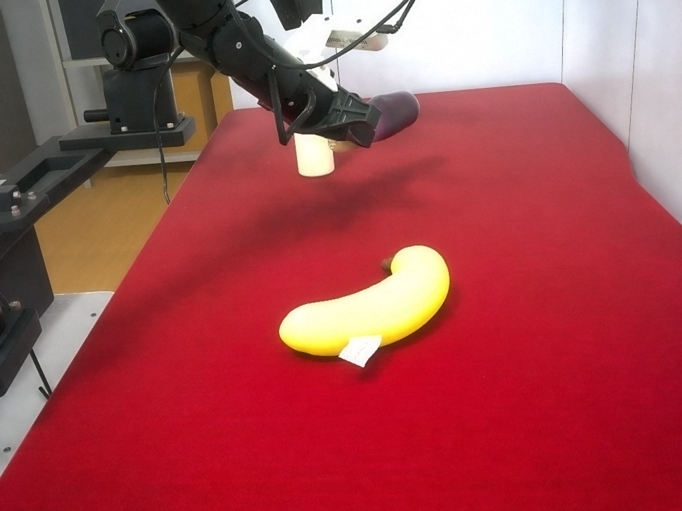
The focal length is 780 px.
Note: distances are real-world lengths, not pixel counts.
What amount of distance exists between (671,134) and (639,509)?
22.23 inches

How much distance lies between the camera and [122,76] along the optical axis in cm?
108.6

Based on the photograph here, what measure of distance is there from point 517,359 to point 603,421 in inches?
3.66

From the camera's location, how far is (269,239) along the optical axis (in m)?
0.868

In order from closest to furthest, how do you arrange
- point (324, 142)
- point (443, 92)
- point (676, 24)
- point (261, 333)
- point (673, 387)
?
point (673, 387) → point (261, 333) → point (676, 24) → point (324, 142) → point (443, 92)

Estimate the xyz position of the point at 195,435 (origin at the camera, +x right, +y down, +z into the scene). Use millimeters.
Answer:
(-105, 130, 559)

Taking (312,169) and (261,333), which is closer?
(261,333)

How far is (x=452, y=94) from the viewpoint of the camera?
1.379m

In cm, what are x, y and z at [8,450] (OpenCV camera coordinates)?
(-35.8, 20.9, 83.5)

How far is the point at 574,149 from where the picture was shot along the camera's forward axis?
41.28 inches

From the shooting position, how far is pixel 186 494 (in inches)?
19.82

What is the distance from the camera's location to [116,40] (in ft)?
3.449

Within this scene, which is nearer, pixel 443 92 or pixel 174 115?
pixel 174 115

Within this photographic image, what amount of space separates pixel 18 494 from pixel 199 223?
0.457m

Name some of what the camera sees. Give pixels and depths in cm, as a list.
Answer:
- yellow plush banana (376, 308): 61.8 cm

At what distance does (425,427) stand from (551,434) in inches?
3.33

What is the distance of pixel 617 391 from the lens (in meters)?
0.560

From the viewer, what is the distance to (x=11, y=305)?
2.016 feet
